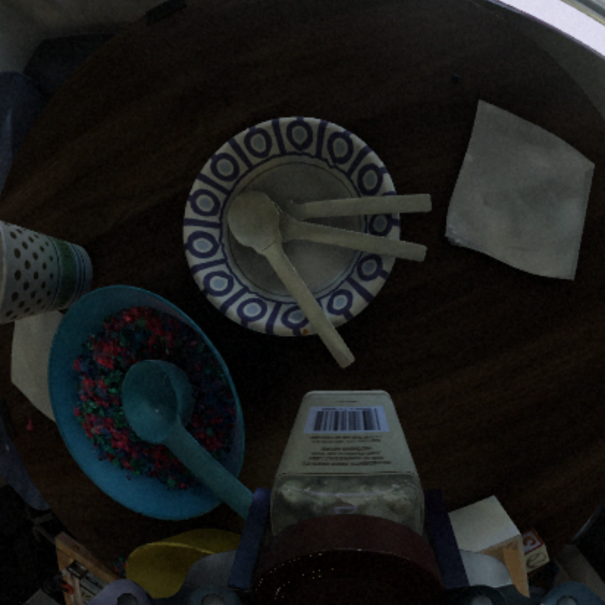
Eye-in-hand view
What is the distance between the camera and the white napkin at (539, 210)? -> 0.221 meters
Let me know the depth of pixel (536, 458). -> 0.240 meters
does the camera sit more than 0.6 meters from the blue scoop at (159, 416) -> no
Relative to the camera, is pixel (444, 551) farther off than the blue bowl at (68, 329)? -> no
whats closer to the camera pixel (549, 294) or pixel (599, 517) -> pixel (549, 294)
